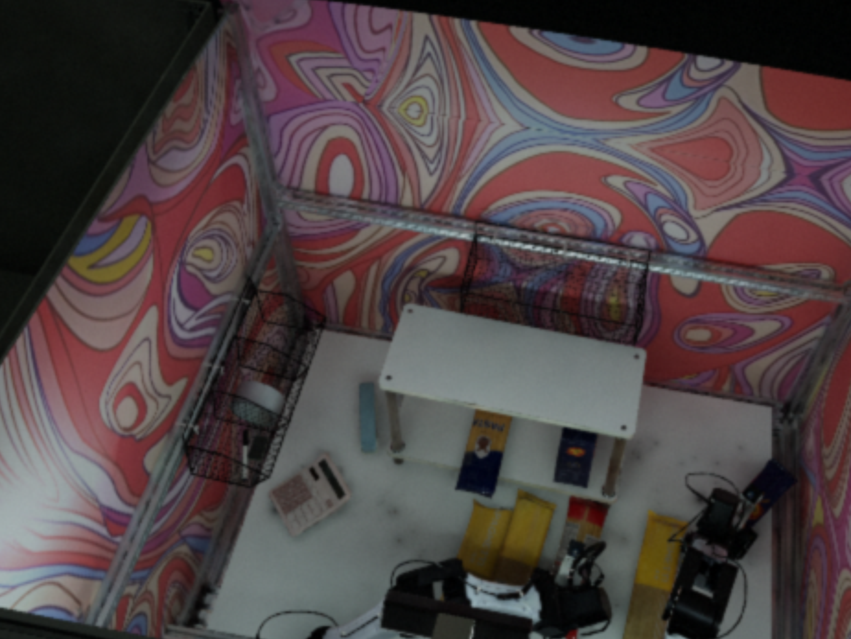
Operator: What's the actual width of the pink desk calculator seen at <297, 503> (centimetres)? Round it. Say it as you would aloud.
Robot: Fifteen centimetres
